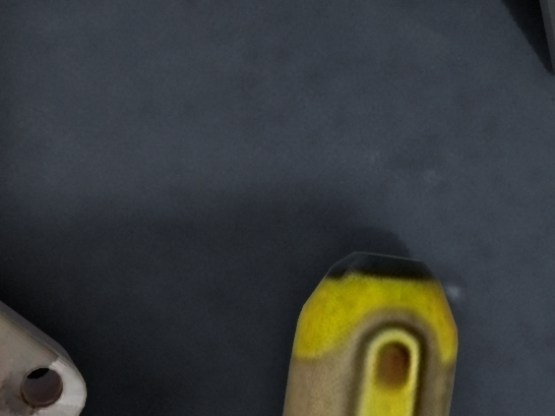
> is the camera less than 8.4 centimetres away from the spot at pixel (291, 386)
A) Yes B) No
B
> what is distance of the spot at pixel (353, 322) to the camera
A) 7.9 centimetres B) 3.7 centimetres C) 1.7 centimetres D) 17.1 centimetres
D
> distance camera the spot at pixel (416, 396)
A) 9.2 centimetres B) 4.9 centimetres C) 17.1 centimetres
C
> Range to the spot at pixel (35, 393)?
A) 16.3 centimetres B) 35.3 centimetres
A
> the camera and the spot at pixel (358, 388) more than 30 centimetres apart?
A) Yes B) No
B
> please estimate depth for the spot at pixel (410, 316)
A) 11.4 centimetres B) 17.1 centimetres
B
